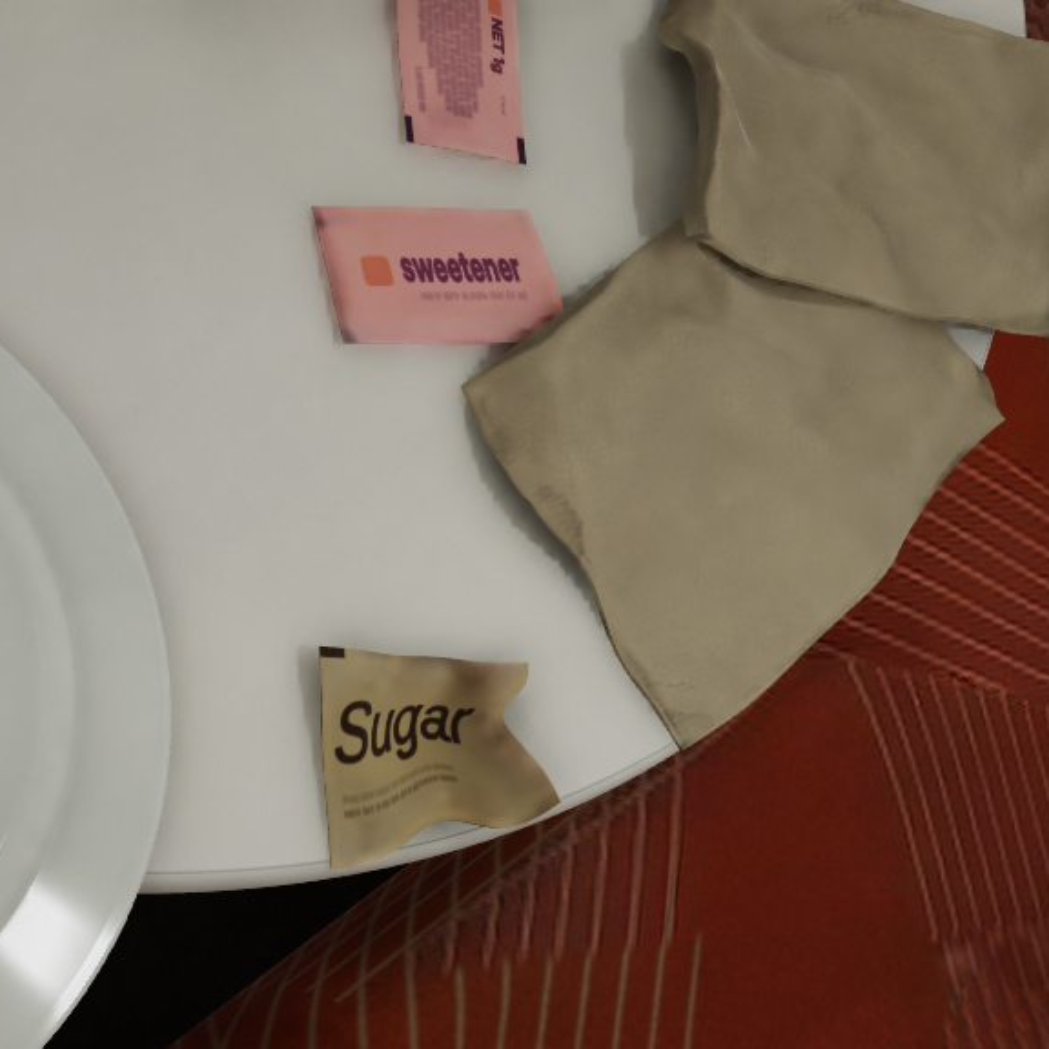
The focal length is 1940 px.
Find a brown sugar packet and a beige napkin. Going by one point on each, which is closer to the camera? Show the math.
Brown sugar packet: pixel (439, 731), depth ≈ 42.6 cm
Beige napkin: pixel (643, 445), depth ≈ 47.0 cm
Comparison: 42.6 < 47.0
Closer to the camera: brown sugar packet
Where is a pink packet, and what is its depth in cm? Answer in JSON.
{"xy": [478, 119], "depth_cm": 48.3}
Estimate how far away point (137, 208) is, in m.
0.428
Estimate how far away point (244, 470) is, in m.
0.425
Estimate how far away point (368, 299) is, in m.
0.452
